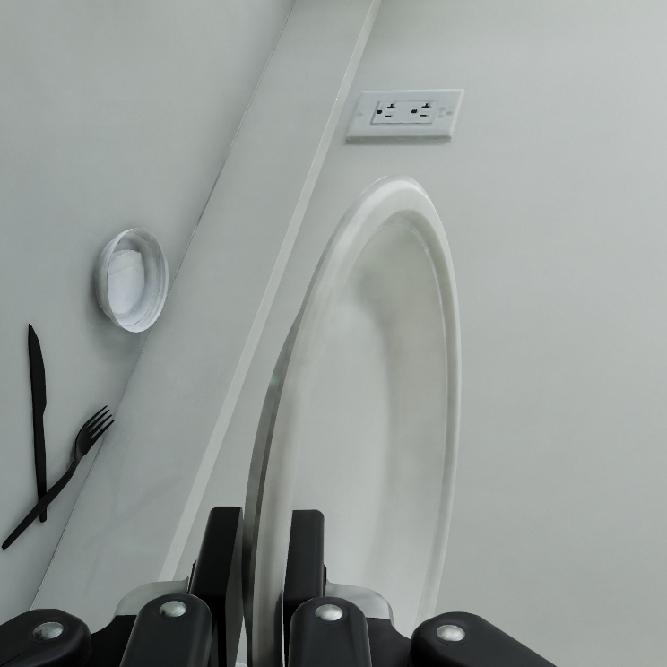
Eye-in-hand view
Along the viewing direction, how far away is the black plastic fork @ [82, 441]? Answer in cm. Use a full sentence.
The black plastic fork @ [82, 441] sits 73.9 cm from the camera.
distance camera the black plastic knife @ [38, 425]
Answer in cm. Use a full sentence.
In camera coordinates, the black plastic knife @ [38, 425] has a depth of 68.6 cm.
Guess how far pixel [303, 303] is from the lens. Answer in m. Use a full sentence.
The estimated depth of pixel [303, 303] from the camera is 0.154 m.
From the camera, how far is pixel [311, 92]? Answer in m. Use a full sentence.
The range from the camera to pixel [311, 92] is 0.951 m.
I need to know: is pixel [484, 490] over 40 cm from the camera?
yes
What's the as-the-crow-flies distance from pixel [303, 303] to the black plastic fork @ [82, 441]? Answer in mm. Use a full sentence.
A string stretched from pixel [303, 303] to the black plastic fork @ [82, 441] would measure 629 mm.
